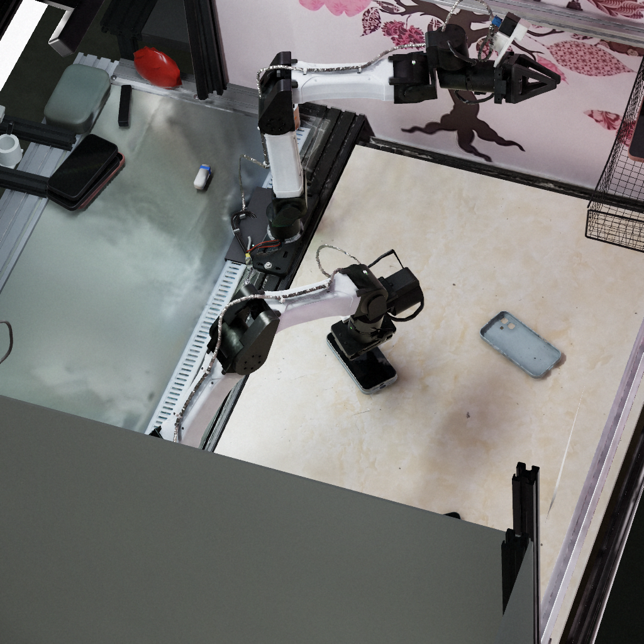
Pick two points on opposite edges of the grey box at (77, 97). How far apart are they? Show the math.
Real size ≈ 10.0 cm
Edge pixels: (56, 86), (100, 110)
Size in pixels = √((100 − 56)² + (110 − 86)²) = 50 px
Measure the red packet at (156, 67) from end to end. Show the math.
Real size ≈ 10.9 cm
Edge pixels: (136, 51), (179, 86)
Size in pixels = √((179 − 136)² + (86 − 51)²) = 55 px
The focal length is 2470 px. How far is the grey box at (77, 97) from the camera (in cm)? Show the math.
Distance = focal length × real size / size in pixels = 2470 × 10.0 / 50 = 494.0 cm
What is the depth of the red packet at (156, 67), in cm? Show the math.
Distance = focal length × real size / size in pixels = 2470 × 10.9 / 55 = 489.5 cm
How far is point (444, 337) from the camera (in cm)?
454.4
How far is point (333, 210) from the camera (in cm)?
473.3
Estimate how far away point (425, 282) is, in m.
4.618
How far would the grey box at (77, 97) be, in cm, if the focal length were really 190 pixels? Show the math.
Distance = focal length × real size / size in pixels = 190 × 10.0 / 50 = 38.0 cm
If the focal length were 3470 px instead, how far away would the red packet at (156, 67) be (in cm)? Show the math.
Distance = focal length × real size / size in pixels = 3470 × 10.9 / 55 = 687.7 cm
